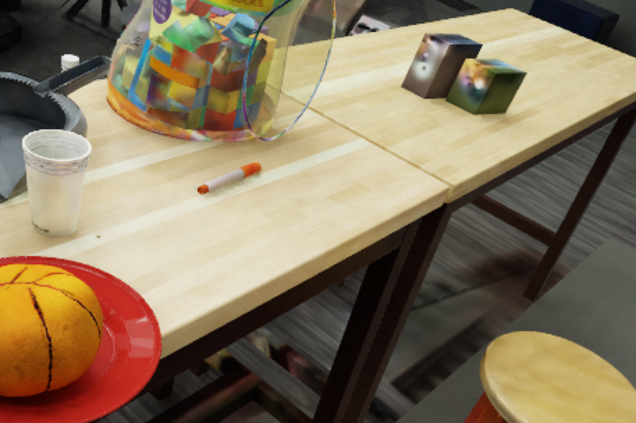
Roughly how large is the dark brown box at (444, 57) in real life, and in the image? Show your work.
Actual size: about 15.6 cm
Edges: (426, 98), (456, 33)
Size in the image = sqrt((456 - 426)^2 + (98 - 33)^2) = 72 px
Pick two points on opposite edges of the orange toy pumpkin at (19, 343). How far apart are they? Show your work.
Actual size: about 12.7 cm
Edges: (19, 264), (19, 396)
Size in the image = 396 - 264 = 132 px
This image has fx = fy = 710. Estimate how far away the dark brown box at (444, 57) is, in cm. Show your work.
Distance = focal length * actual size / size in the image = 710 * 15.6 / 72 = 153.8 cm
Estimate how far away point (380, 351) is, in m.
1.611
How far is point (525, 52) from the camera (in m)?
2.122
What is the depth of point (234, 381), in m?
1.705
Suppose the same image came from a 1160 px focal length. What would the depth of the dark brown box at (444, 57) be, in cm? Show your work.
Distance = focal length * actual size / size in the image = 1160 * 15.6 / 72 = 251.3 cm
